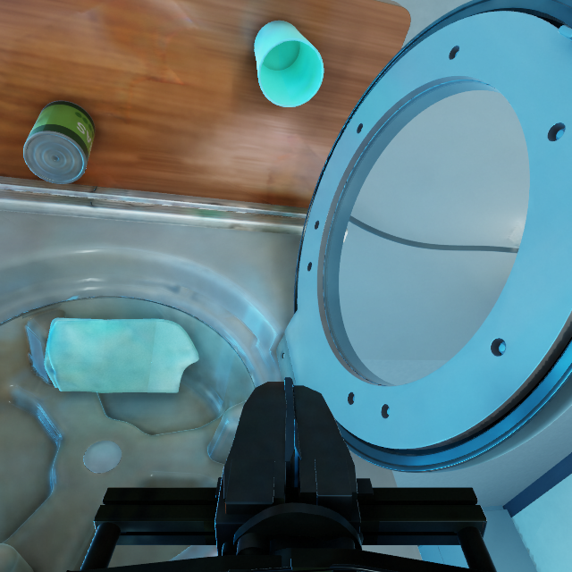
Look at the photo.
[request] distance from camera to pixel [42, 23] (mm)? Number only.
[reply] 348
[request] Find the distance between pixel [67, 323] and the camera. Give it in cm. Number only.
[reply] 37.1
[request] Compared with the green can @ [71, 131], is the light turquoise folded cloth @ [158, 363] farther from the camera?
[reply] Yes
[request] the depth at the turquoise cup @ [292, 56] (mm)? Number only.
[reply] 391
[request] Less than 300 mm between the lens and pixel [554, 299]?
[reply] Yes
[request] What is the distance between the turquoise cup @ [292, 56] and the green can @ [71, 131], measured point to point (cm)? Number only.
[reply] 19.0
